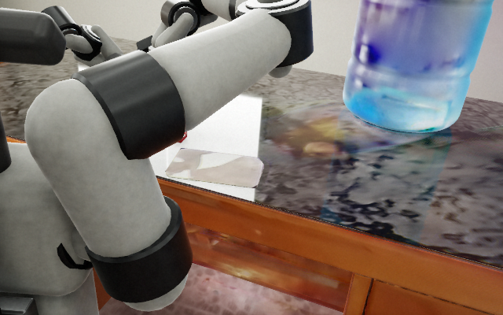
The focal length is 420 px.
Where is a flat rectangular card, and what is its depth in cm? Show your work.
Location: (202, 170)
Edge pixels: (171, 161), (261, 173)
Size in pixels = sqrt((261 - 171)^2 + (173 - 161)^2) = 91 px
Actual size ≈ 15.2 cm
Distance from the camera = focal length * actual size / size in pixels = 420 * 15.2 / 91 = 70.2 cm
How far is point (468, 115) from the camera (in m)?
1.008
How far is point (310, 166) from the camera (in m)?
0.725
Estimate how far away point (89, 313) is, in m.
0.490
